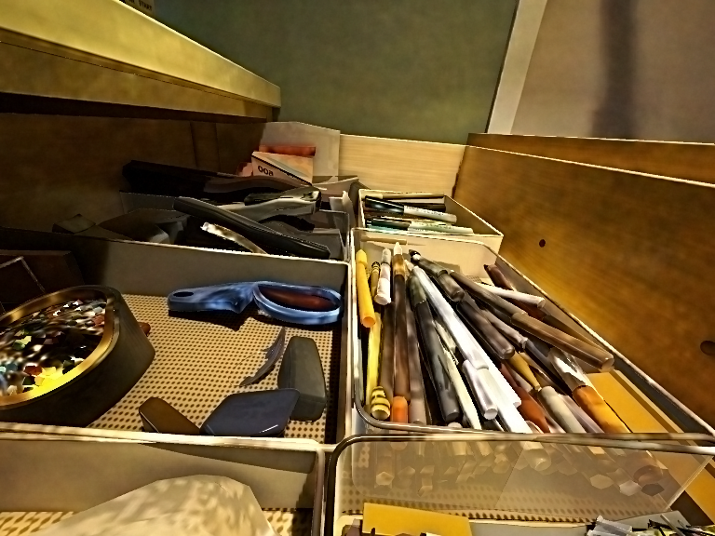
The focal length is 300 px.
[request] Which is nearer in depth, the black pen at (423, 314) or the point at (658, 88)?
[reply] That's the black pen at (423, 314).
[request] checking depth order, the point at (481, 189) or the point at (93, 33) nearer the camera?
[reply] Should be the point at (93, 33).
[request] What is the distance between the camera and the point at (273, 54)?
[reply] Looks like 52.5 cm.
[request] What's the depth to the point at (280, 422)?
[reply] Estimated at 12.6 cm.
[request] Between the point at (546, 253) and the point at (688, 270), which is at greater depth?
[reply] I think the point at (546, 253).
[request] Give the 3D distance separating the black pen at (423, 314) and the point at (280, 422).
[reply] Around 11.3 cm.
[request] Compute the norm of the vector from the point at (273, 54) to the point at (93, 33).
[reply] I get 44.9 cm.
